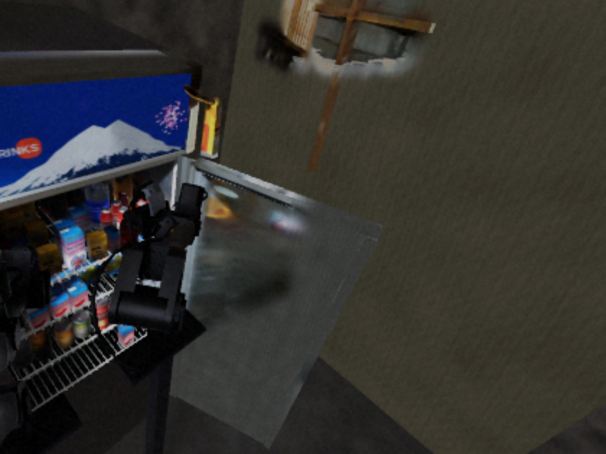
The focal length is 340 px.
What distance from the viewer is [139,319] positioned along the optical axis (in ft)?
1.553

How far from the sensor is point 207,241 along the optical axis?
1.067 m

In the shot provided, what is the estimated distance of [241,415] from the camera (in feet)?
5.139

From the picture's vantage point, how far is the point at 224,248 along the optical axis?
106.4 cm

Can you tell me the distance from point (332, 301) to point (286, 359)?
357mm

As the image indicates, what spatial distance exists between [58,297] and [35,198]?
14.48 inches

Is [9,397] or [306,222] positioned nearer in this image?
[9,397]

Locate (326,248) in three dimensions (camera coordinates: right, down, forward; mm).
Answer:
(58, 58, 966)

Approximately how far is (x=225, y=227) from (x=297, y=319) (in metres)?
0.387

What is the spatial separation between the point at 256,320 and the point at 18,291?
0.748 meters

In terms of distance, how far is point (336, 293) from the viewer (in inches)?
41.09

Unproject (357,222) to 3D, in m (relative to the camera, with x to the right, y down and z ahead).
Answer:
(0.129, -0.013, 0.889)

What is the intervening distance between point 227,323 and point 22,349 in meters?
0.630

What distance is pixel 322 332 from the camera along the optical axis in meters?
1.130

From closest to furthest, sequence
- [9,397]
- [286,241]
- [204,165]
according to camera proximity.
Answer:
[9,397] → [204,165] → [286,241]

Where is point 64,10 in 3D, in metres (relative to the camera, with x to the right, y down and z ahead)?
(-0.717, -0.650, 0.898)

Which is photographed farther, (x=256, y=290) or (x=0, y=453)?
(x=256, y=290)

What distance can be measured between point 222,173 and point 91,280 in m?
0.562

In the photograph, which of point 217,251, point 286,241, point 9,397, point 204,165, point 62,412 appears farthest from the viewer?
point 217,251

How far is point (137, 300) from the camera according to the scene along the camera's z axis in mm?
474

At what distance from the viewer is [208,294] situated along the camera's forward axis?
1200 millimetres

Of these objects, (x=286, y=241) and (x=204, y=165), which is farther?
(x=286, y=241)

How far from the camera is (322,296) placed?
106.3 centimetres
